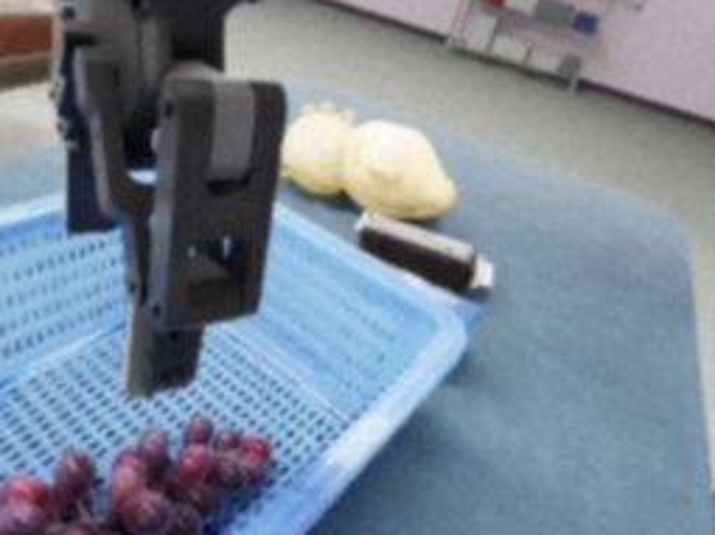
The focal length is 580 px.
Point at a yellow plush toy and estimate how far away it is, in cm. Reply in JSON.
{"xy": [335, 161], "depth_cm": 65.4}
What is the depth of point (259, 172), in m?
0.128
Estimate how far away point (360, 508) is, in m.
0.351
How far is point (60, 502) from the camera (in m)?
0.293
